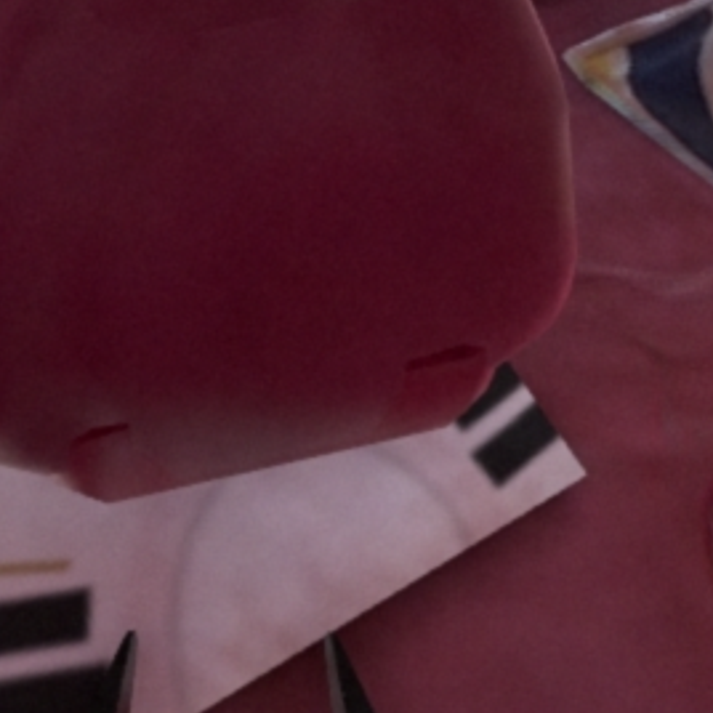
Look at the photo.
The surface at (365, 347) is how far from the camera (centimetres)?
Approx. 7.8cm
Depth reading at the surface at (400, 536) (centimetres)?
Approx. 15.3cm
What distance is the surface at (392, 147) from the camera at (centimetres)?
Approx. 4.8cm
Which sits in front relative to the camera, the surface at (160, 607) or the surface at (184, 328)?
The surface at (184, 328)
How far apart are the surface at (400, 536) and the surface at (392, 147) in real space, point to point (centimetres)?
Approx. 12.5cm
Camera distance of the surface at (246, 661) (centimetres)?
Approx. 13.0cm
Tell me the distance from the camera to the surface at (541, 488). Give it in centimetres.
Approx. 17.2cm
